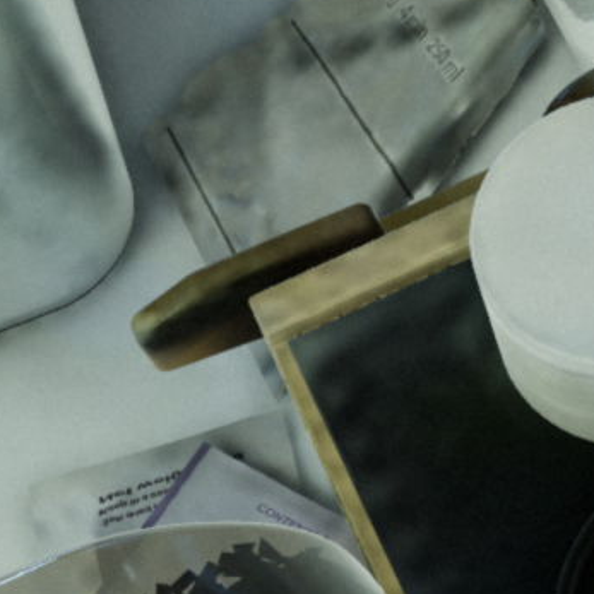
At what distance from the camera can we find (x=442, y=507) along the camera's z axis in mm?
646

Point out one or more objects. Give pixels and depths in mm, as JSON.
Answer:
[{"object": "crumpled grey packaging", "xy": [368, 52], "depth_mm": 929}]

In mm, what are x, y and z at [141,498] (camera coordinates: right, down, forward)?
(-45, 59, 878)

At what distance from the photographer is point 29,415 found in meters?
0.903

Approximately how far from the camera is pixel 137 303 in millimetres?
914

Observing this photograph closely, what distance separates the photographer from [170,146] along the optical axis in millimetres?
933

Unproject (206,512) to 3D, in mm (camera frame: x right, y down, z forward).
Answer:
(-26, 62, 864)

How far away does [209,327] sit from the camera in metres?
0.708

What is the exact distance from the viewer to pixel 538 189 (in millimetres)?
629

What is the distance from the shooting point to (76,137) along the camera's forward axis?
2.852 ft

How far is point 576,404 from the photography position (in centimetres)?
63.1

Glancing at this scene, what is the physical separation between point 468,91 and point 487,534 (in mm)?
298

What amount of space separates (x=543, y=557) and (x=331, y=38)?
32.8cm
